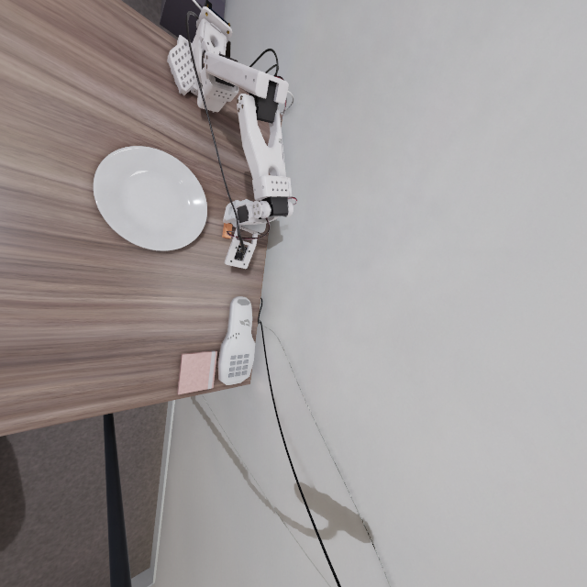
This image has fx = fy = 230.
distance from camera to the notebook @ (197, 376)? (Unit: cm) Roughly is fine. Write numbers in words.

fifty centimetres

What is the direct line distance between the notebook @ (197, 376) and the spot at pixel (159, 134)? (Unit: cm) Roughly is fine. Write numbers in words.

forty-seven centimetres

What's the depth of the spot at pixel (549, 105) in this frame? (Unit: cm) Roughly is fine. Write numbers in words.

twenty-four centimetres

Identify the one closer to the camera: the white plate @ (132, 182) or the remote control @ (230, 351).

the white plate

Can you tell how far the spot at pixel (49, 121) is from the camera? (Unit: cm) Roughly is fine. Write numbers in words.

thirty-three centimetres

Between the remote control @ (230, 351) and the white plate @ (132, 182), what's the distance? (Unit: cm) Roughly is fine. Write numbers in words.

thirty-seven centimetres

